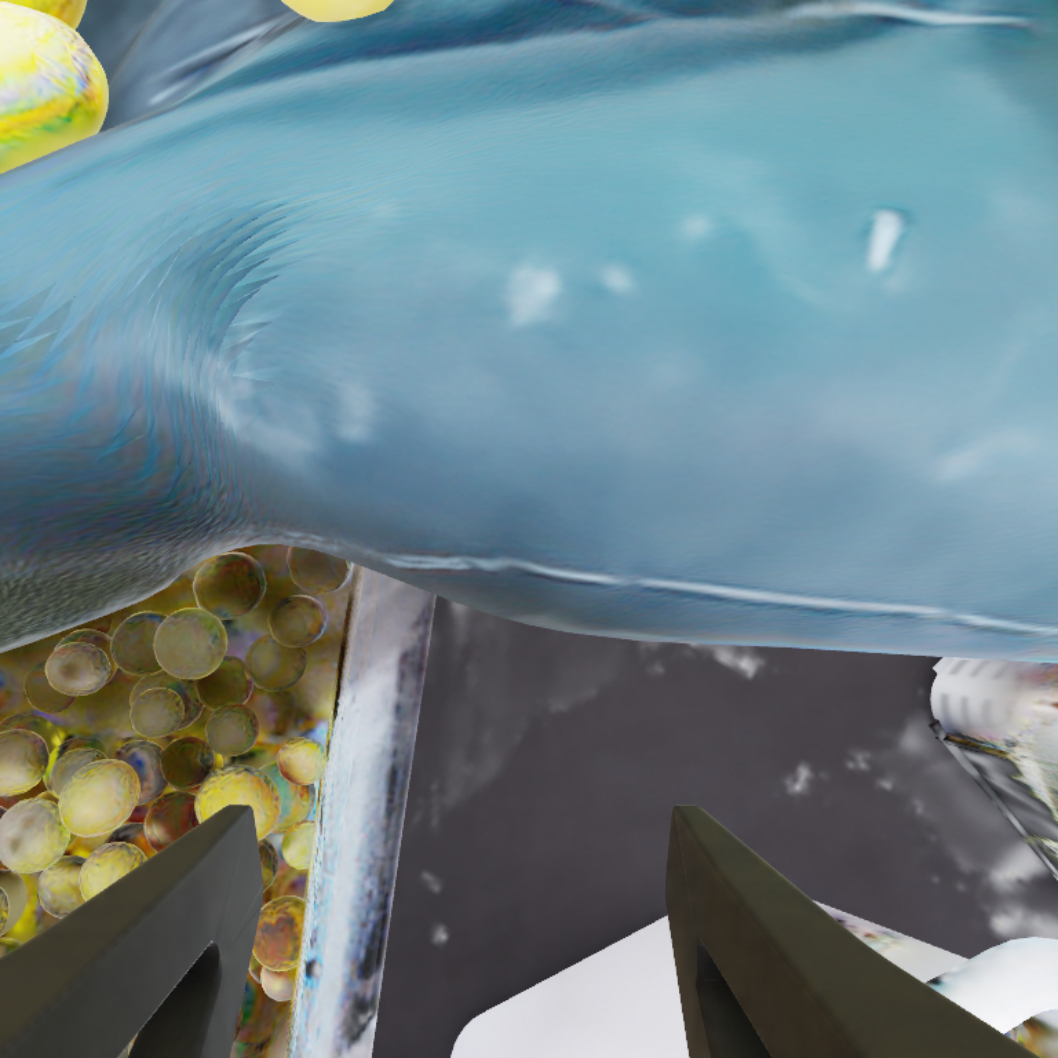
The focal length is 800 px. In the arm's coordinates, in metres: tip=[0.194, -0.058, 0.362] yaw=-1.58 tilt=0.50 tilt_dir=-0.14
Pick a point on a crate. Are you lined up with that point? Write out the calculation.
Crate: pixel (350, 973)
Spot straight below the gripper: (444, 669)
Gap right in the image ≈ -0.029 m
Gap up in the image ≈ -0.081 m
Image right, in the arm's axes = (cos(yaw), sin(yaw)) = (cos(-1.58), sin(-1.58)) = (-0.009, -1.000)
Image up, in the arm's axes = (-sin(yaw), cos(yaw)) = (1.000, -0.009)
Move = gap right × image right + gap up × image up = -0.029 × (-0.009, -1.000) + (-0.081) × (1.000, -0.009) = (-0.081, 0.030) m
Goal = tip + move = (0.194, -0.058) + (-0.081, 0.030) = (0.113, -0.028) m
Distance to move = √((-0.081)² + 0.030²) = 0.086 m
Lined up (within 0.02 m)? 0.086 ≥ 0.02, so no
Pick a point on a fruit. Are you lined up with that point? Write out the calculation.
Fruit: pixel (6, 119)
Spot straight below the gripper: (444, 669)
Gap right in the image ≈ -0.076 m
Gap up in the image ≈ 0.110 m
Image right, in the arm's axes = (cos(yaw), sin(yaw)) = (cos(-1.58), sin(-1.58)) = (-0.009, -1.000)
Image up, in the arm's axes = (-sin(yaw), cos(yaw)) = (1.000, -0.009)
Move = gap right × image right + gap up × image up = -0.076 × (-0.009, -1.000) + 0.110 × (1.000, -0.009) = (0.111, 0.075) m
Goal = tip + move = (0.194, -0.058) + (0.111, 0.075) = (0.305, 0.017) m
Distance to move = √(0.111² + 0.075²) = 0.134 m
Lined up (within 0.02 m)? 0.134 ≥ 0.02, so no
